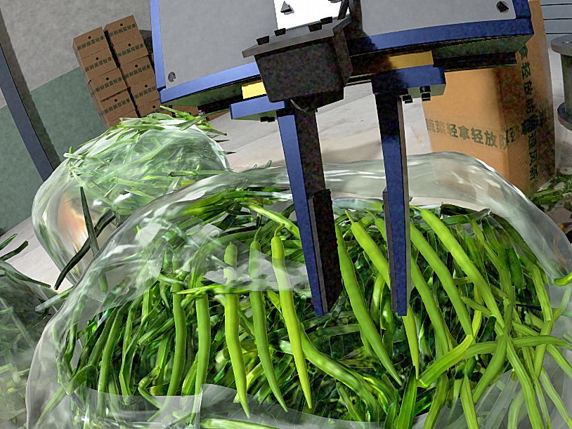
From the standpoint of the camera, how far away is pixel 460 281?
0.36 m

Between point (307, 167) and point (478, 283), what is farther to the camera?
point (478, 283)

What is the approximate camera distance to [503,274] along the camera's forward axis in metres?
0.35

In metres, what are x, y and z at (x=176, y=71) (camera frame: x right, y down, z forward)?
(-0.048, -0.061, 0.144)

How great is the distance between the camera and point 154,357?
378mm

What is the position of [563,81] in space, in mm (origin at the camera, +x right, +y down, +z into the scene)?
(303, -145, 296)

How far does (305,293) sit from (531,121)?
59.0 cm

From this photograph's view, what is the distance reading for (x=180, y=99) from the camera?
150 millimetres

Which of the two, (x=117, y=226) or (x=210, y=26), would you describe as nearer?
(x=210, y=26)

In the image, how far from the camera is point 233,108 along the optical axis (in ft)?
0.46

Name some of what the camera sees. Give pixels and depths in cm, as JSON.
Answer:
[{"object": "long green pepper", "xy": [232, 317], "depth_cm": 32.2}, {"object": "thin green pepper", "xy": [206, 331], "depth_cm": 31.3}, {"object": "pale green pepper", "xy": [298, 354], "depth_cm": 28.4}]

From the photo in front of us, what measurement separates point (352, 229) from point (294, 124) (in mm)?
285

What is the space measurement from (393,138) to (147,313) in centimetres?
33.6

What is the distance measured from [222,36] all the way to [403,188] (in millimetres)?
93

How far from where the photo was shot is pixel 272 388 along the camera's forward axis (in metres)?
0.27

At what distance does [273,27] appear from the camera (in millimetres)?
124

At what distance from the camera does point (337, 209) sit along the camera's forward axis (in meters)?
0.46
